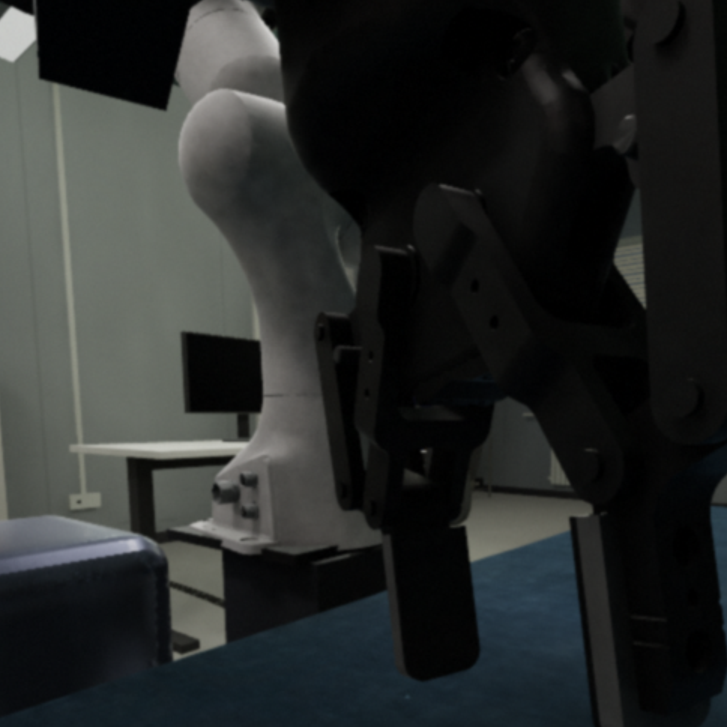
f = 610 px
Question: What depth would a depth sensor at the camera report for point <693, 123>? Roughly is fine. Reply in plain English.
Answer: Around 8 cm.

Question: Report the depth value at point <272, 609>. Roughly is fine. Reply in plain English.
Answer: 55 cm, roughly.

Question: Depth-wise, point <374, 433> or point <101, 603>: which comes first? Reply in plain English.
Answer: Point <374, 433>, it seems.

